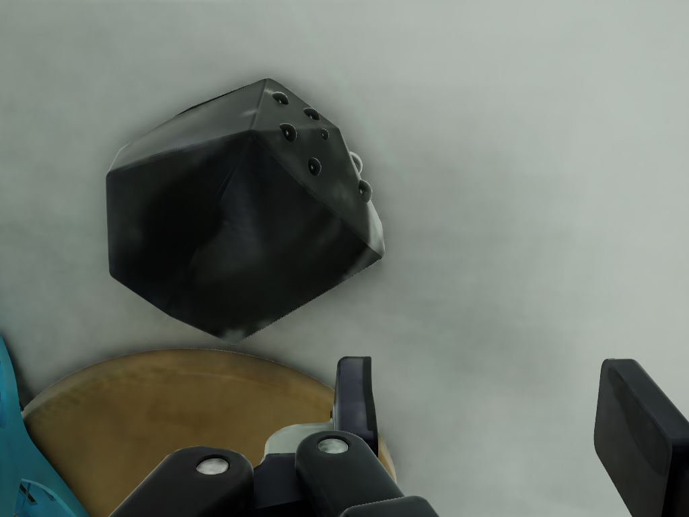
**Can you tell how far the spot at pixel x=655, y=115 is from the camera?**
244 mm.

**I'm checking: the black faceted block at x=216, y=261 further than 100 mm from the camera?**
Yep.

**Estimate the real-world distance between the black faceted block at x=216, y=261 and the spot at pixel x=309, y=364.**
92 mm.

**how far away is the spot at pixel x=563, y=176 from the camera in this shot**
255 mm.

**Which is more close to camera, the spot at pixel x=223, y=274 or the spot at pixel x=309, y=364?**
The spot at pixel x=223, y=274.

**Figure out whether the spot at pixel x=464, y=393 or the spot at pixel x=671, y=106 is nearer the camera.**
The spot at pixel x=671, y=106.

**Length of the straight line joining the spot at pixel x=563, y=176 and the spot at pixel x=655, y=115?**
33 mm.

